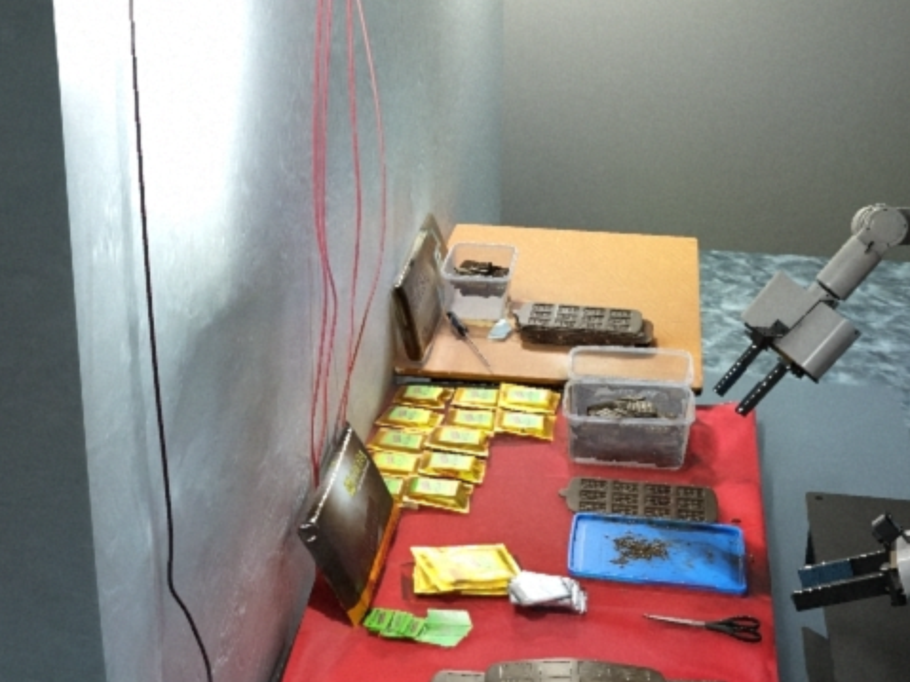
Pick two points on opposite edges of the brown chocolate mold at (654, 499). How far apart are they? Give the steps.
Physical span ≈ 22.2 cm
Opposite edges: (558, 492), (717, 505)
Apparent span = √((717 − 558)² + (505 − 492)²) = 160 px
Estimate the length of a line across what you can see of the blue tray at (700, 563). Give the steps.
Physical span ≈ 22.9 cm
Opposite edges: (570, 543), (744, 560)
Apparent span = √((744 − 570)² + (560 − 543)²) = 175 px
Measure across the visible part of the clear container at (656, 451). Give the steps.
Physical span ≈ 17.8 cm
Opposite edges: (566, 419), (689, 427)
Apparent span = √((689 − 566)² + (427 − 419)²) = 123 px
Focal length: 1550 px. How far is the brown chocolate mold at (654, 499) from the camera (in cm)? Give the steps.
Depth = focal length × physical span / apparent span = 1550 × 22.2 / 160 = 215.1 cm
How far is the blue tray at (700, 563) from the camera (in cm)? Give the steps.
Depth = focal length × physical span / apparent span = 1550 × 22.9 / 175 = 202.8 cm
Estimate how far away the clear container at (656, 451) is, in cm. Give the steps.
Depth = focal length × physical span / apparent span = 1550 × 17.8 / 123 = 224.3 cm
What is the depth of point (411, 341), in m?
2.594
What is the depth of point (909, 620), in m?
1.981
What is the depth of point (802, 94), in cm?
397.9
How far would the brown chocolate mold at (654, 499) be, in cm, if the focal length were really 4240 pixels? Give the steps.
Depth = focal length × physical span / apparent span = 4240 × 22.2 / 160 = 588.3 cm
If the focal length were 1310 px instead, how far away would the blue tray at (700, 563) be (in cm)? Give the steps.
Depth = focal length × physical span / apparent span = 1310 × 22.9 / 175 = 171.4 cm
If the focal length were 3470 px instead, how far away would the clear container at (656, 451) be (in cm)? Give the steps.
Depth = focal length × physical span / apparent span = 3470 × 17.8 / 123 = 502.2 cm
